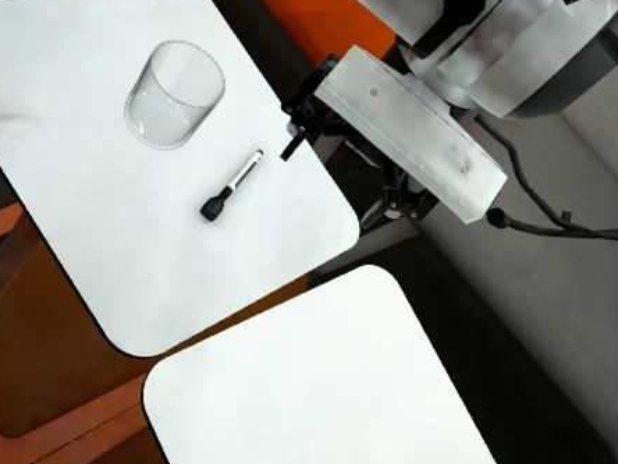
Checking: how far is the table at column 121, row 230 from my camera right now, in centimeters? Answer in a sentence. -> Relative to the camera, the table at column 121, row 230 sits at a depth of 68.8 cm.
Checking: how far is the glass cup at column 162, row 102 from my camera right now, in centimeters? Answer in a sentence. -> Relative to the camera, the glass cup at column 162, row 102 sits at a depth of 68.8 cm.
Checking: how far is pixel column 85, row 452 from my camera right now, in centimeters? Answer in a sentence. -> Relative to the camera, pixel column 85, row 452 sits at a depth of 117.7 cm.
Checking: how far is pixel column 178, row 367 from my camera right now, in centimeters? Answer in a sentence. -> Relative to the camera, pixel column 178, row 367 sits at a depth of 65.8 cm.
Checking: how far is pixel column 341, row 436 from my camera right now, in centimeters? Answer in a sentence. -> Relative to the camera, pixel column 341, row 436 sits at a depth of 71.9 cm.
Checking: how far is pixel column 454, row 38 from my camera right now, in centimeters? Answer in a sentence. -> Relative to the camera, pixel column 454, row 38 sits at a depth of 34.6 cm.
